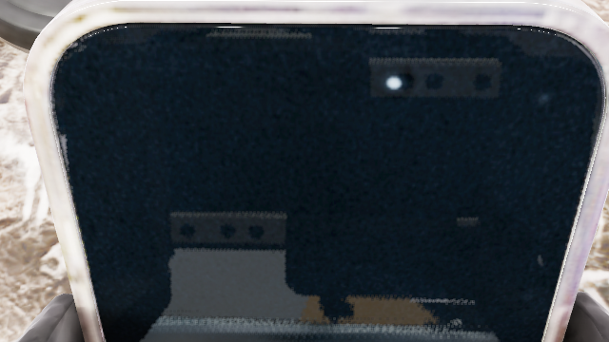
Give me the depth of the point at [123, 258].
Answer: 9.6 cm
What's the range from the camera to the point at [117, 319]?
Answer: 10.3 cm
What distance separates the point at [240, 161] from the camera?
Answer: 8.7 cm
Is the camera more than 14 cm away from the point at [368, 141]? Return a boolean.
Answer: false
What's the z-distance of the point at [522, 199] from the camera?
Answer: 8.9 cm
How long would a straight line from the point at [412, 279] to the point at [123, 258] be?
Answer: 4.2 cm
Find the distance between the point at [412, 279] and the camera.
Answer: 9.7 cm
